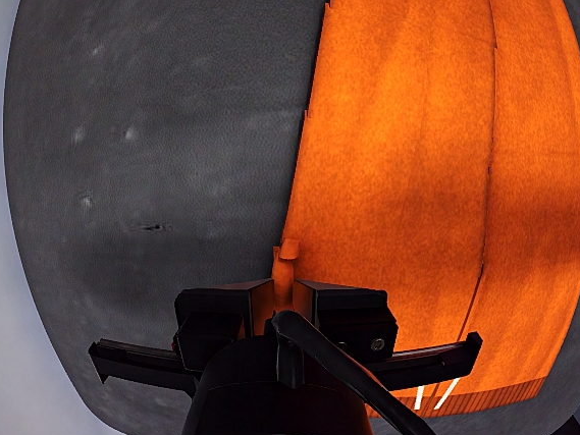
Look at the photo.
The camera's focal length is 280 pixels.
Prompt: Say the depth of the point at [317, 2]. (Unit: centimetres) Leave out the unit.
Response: 14.6

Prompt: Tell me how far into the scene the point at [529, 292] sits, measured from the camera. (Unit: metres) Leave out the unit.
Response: 0.151

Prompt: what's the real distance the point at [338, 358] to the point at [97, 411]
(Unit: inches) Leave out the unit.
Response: 19.6

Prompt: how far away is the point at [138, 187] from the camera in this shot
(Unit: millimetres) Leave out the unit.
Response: 193

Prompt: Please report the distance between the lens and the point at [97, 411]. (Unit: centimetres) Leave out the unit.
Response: 29.2

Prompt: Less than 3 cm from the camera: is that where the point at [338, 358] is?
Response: no

